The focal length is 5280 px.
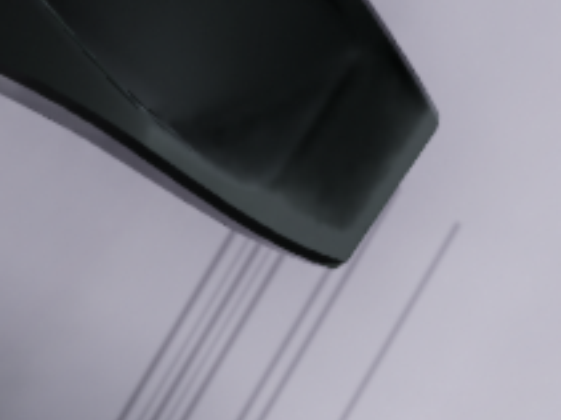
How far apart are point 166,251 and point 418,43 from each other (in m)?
0.038

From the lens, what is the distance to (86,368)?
1.924 feet

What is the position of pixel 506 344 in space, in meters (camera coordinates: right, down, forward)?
(0.025, 0.015, 0.595)

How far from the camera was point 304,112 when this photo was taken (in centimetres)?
54.2

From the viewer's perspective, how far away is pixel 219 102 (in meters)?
0.537

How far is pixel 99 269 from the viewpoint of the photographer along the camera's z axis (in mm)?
588

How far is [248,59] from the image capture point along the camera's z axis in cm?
53.8

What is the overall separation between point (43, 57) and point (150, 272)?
0.256ft

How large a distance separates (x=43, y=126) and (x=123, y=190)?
1.1 centimetres

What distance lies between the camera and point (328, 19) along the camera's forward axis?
54.3 cm

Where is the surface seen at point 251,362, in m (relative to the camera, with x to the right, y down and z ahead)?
(-0.003, 0.017, 0.589)

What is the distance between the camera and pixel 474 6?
60.0 cm

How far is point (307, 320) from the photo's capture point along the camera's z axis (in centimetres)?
59.1

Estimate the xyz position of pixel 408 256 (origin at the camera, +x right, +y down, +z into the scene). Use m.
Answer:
(0.014, 0.005, 0.594)

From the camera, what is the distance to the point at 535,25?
1.972 feet
